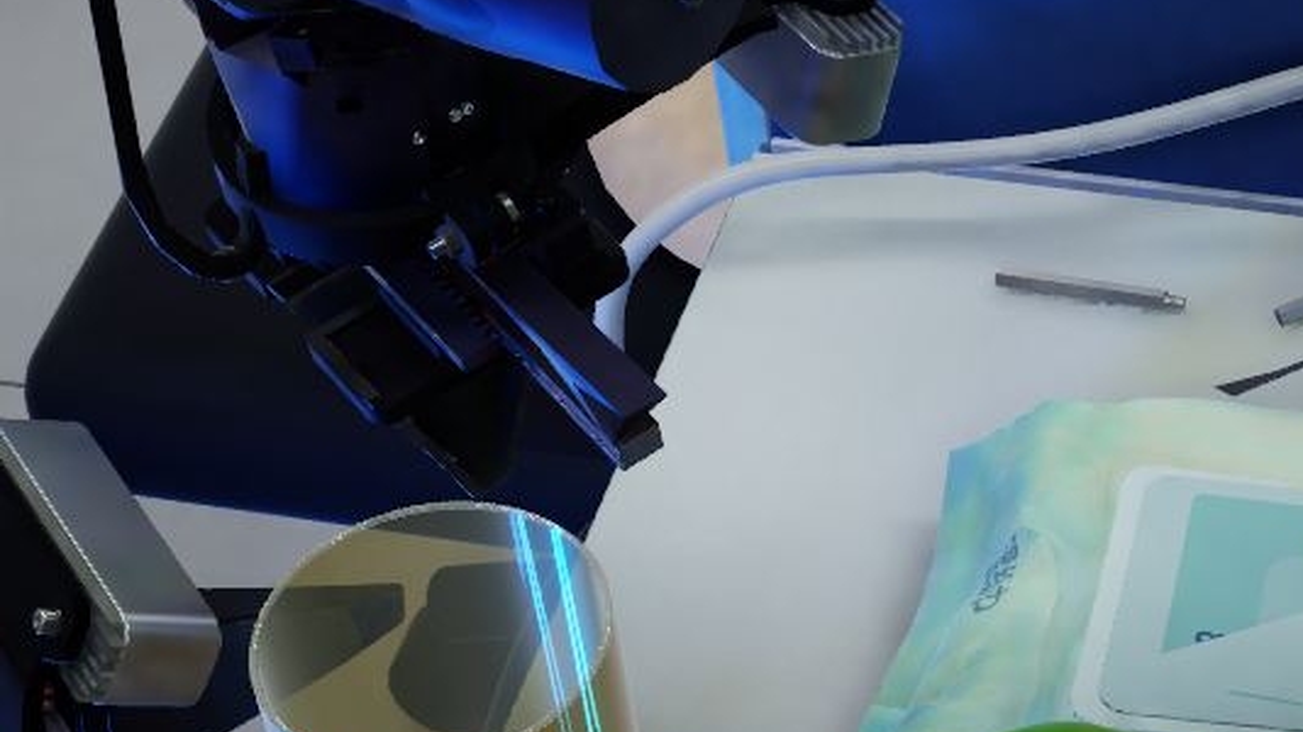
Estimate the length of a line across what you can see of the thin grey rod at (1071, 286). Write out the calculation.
True size ≈ 5.1 cm
Edges: (995, 276), (1185, 303)
Apparent size = √((1185 - 995)² + (303 - 276)²) = 192 px
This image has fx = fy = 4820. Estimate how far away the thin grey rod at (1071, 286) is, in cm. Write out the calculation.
Distance from the camera = focal length · true size / apparent size = 4820 · 5.1 / 192 = 128.0 cm
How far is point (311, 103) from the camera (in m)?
0.892
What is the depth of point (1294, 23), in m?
1.223
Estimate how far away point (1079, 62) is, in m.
1.254
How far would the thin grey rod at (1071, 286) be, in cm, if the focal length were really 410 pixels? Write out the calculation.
Distance from the camera = focal length · true size / apparent size = 410 · 5.1 / 192 = 10.9 cm
